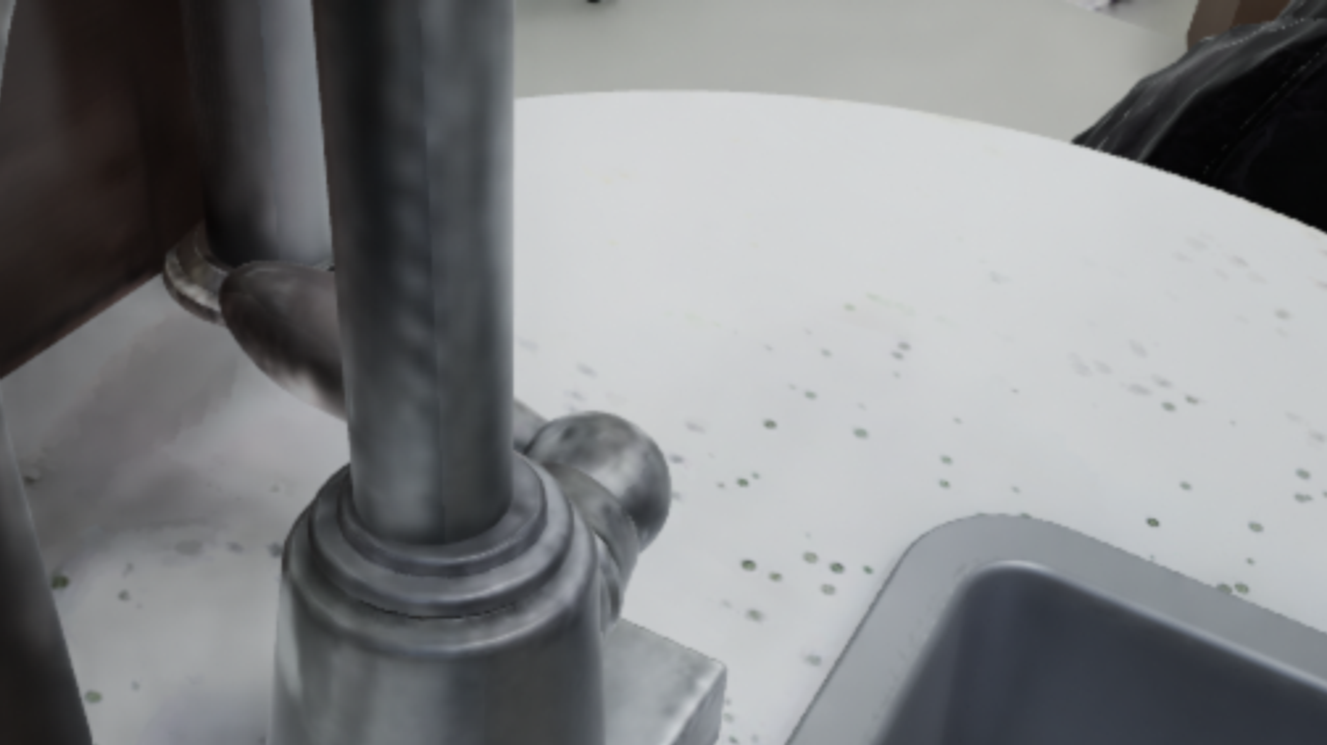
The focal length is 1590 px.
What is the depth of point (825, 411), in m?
0.34
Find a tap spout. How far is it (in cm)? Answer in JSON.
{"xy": [404, 182], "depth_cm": 15.5}
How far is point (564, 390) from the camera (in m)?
0.33
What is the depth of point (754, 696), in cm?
28.0
